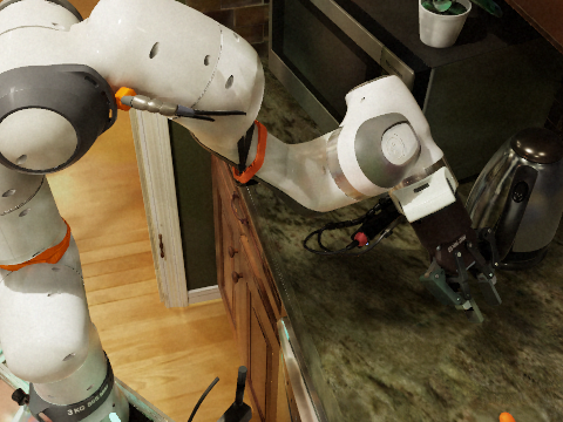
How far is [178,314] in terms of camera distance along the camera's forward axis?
7.213 feet

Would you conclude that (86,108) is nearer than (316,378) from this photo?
Yes

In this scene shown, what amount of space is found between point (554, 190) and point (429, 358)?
0.328 m

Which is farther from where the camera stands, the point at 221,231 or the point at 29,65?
the point at 221,231

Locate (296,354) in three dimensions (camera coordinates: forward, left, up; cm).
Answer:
(111.1, -2.4, -23.9)

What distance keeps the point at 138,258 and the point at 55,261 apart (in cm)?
155.4

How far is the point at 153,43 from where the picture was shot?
1.987ft

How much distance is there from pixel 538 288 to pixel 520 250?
0.076 metres

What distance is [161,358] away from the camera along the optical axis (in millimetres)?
2079

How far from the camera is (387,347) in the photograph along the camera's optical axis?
3.463 ft

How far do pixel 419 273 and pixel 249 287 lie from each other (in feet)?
1.515

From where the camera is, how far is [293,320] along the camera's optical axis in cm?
109.5

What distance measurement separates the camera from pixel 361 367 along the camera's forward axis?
3.374 ft

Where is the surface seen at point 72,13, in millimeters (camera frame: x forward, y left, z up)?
(677, 215, 203)

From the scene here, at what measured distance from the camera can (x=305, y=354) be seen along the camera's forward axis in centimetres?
105.2

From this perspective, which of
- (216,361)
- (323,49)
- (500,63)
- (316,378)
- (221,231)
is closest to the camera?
(316,378)

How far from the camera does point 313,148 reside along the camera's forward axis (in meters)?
0.841

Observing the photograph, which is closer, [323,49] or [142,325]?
[323,49]

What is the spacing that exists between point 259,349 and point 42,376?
31.86 inches

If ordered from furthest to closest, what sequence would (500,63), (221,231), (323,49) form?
(221,231)
(323,49)
(500,63)

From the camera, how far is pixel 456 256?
0.897 metres

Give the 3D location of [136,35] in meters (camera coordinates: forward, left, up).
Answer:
(0.599, 0.131, 0.159)

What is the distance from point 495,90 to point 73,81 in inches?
32.57
